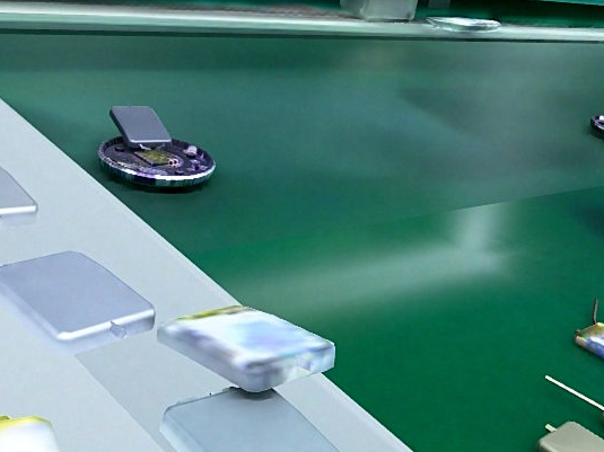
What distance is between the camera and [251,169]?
0.377 metres

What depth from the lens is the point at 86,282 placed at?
14.7cm

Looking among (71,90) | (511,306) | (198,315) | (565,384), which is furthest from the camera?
(71,90)

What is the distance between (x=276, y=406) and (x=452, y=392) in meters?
0.130

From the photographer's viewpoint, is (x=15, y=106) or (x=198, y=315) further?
(x=15, y=106)

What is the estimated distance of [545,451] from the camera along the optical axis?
22.3 cm

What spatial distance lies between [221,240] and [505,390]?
4.35 inches

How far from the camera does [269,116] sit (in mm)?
448

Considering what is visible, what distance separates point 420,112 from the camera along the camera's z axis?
509 millimetres

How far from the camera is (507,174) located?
1.426 ft

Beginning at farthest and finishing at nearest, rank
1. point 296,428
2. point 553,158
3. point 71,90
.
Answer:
1. point 553,158
2. point 71,90
3. point 296,428

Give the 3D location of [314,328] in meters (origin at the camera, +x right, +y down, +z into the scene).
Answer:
(0.004, 0.030, 0.266)

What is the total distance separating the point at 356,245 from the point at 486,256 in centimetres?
5.1

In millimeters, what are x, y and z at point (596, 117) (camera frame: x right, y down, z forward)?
(183, -68, 549)

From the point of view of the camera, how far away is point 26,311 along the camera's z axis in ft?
0.452

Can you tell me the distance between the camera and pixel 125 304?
0.143 meters

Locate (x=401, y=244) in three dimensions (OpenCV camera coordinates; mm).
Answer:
(37, 7, 334)

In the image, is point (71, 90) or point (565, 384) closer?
point (565, 384)

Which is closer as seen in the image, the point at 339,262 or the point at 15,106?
the point at 339,262

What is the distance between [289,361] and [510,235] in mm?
248

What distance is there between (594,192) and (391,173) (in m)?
0.108

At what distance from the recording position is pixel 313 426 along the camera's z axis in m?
0.124

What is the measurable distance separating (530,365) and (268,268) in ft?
0.293
